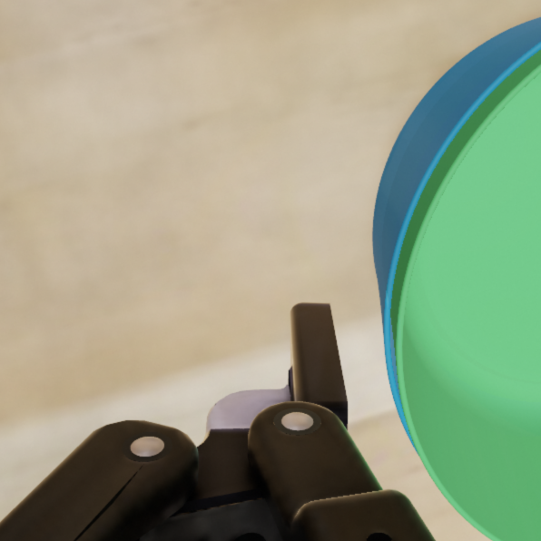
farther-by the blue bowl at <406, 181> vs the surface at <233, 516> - 6.6 cm
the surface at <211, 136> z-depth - 20.9 cm
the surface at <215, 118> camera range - 20.8 cm
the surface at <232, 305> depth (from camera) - 22.5 cm
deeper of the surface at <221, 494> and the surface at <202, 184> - the surface at <202, 184>
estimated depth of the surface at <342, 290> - 22.9 cm
